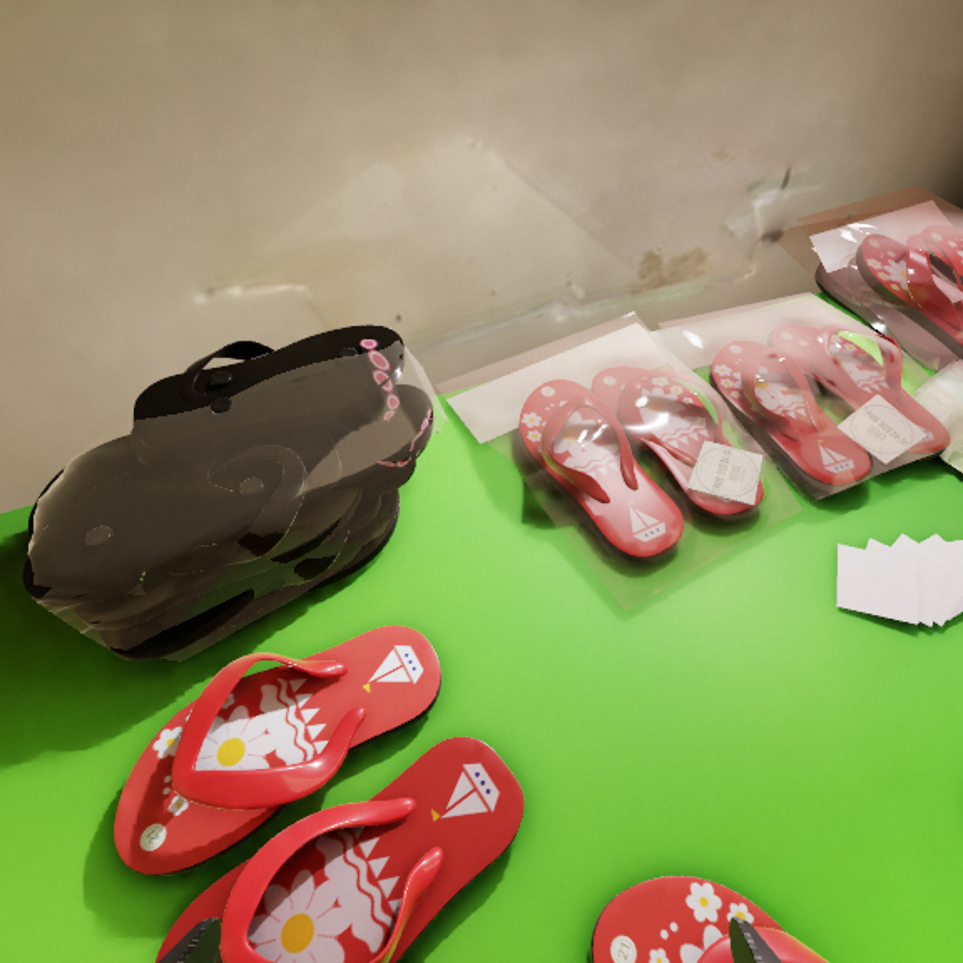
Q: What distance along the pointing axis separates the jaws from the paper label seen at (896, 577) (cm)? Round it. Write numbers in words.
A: Twenty-nine centimetres.
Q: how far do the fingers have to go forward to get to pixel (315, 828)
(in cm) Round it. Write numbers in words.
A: Fifteen centimetres.
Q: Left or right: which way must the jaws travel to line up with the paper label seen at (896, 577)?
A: Right.
